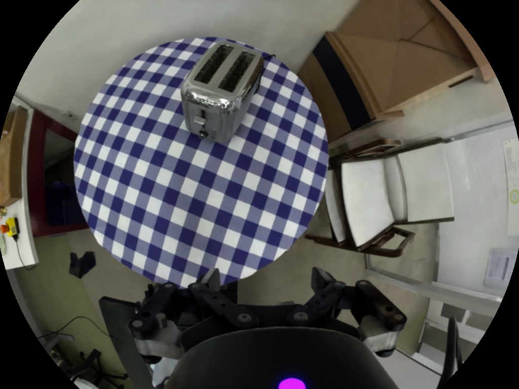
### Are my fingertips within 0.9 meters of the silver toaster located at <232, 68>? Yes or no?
yes

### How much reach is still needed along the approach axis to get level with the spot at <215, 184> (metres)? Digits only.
0.328

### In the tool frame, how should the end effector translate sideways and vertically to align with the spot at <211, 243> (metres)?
0.142 to the left, 0.047 down

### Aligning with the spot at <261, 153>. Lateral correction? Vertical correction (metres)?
0.000 to the left, 0.215 up

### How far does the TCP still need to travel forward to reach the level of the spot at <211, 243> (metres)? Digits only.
0.324

